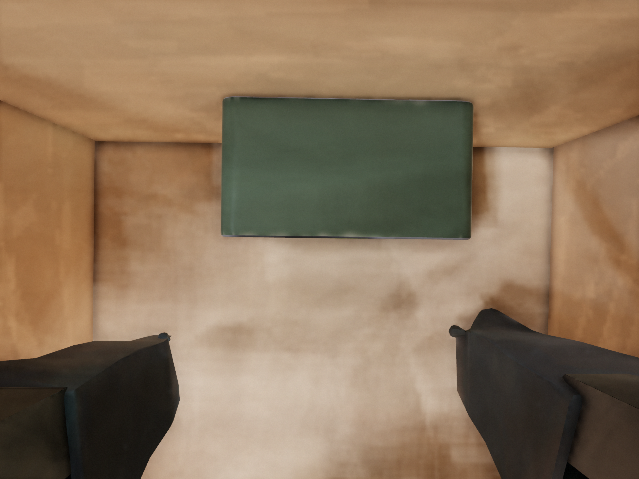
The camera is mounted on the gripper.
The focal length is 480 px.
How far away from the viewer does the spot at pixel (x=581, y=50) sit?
Looks like 5.2 cm.

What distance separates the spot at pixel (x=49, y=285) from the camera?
Looks like 9.0 cm.

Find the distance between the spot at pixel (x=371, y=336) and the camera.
About 10.8 cm.

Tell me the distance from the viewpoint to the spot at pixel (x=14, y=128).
Somewhere near 7.9 cm.

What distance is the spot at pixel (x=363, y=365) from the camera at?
10.8 cm from the camera.

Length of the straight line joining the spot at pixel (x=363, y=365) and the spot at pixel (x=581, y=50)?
Around 7.7 cm, point to point.

